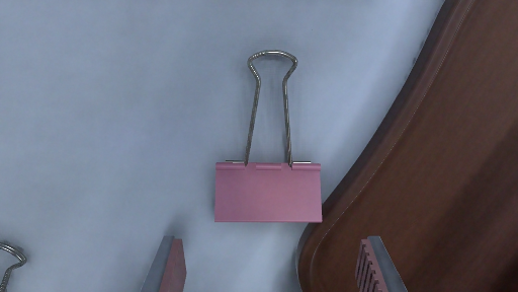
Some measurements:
Query: Looking at the image, how far left or right of the fingertips is the pink binder clip located at (256,189)?
Result: 0.2 inches to the left
Query: Do you know how far the fingertips are from the point at (6,290)?
A. 9.3 inches B. 6.3 inches
Result: B
Query: Which way is the point at (243,144), left or right of the gripper jaws?
A. right B. left
Result: B
